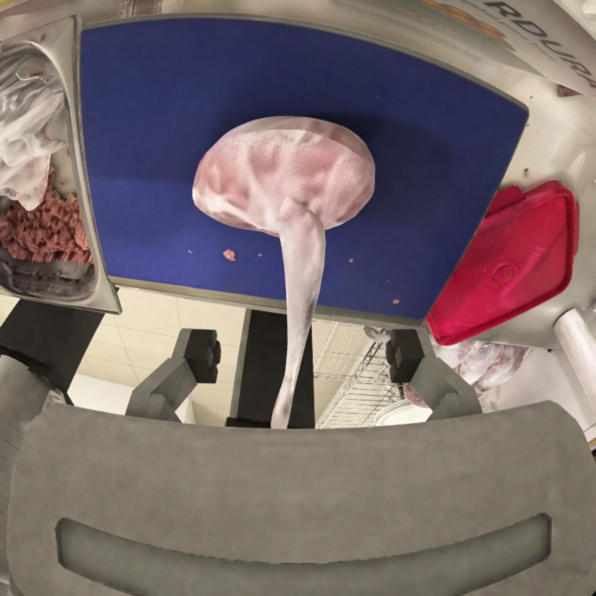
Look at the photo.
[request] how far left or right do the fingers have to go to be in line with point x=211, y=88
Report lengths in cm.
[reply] left by 5.6 cm
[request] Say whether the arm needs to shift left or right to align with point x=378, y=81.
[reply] right
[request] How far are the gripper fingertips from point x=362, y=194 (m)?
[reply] 0.075 m
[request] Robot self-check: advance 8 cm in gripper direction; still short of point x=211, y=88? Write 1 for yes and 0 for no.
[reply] 1
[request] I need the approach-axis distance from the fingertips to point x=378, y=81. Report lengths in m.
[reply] 0.116 m
